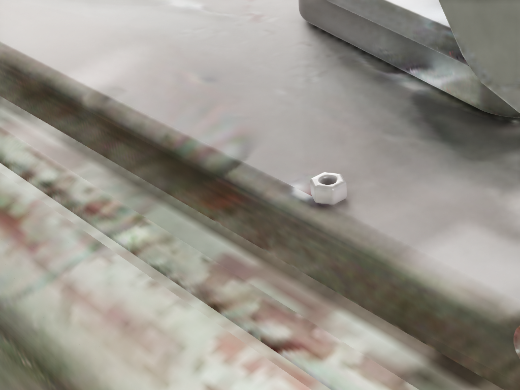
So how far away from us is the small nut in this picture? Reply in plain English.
26.8 centimetres from the camera.
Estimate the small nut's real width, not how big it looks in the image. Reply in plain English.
1.0 centimetres, roughly.
